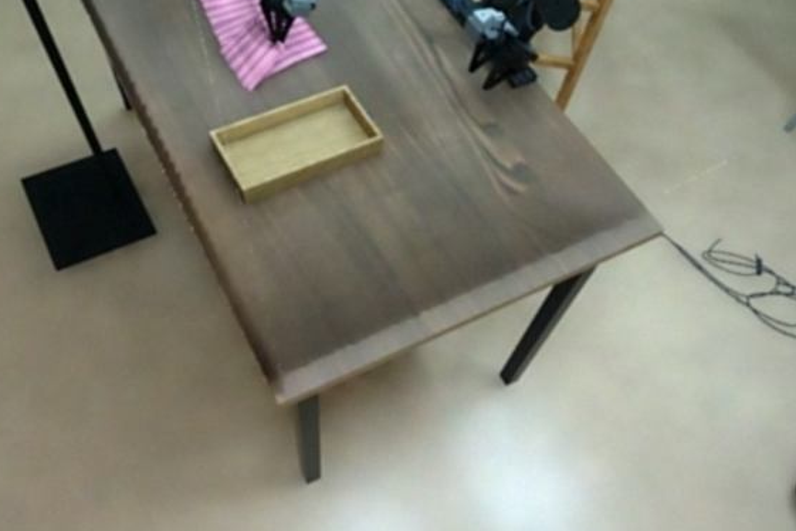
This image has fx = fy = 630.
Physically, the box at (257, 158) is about 0.3 m in length.
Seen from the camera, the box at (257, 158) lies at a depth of 1.2 m.
